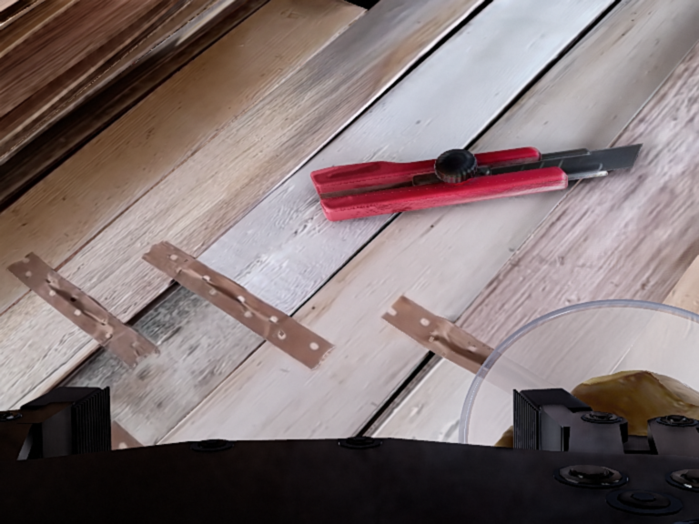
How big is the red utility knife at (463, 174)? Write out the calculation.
Actual span: about 18.0 cm
Opposite edges: (319, 195), (639, 150)
Span in the image = sqrt((639 - 319)^2 + (195 - 150)^2) = 323 px
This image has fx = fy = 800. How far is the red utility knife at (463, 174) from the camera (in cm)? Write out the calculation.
Distance from the camera = focal length * actual span / span in the image = 800 * 18.0 / 323 = 44.6 cm
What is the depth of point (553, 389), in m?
0.139
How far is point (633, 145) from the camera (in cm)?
44.4
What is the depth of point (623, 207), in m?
0.425
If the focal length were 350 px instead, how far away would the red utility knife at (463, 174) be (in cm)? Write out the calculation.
Distance from the camera = focal length * actual span / span in the image = 350 * 18.0 / 323 = 19.5 cm
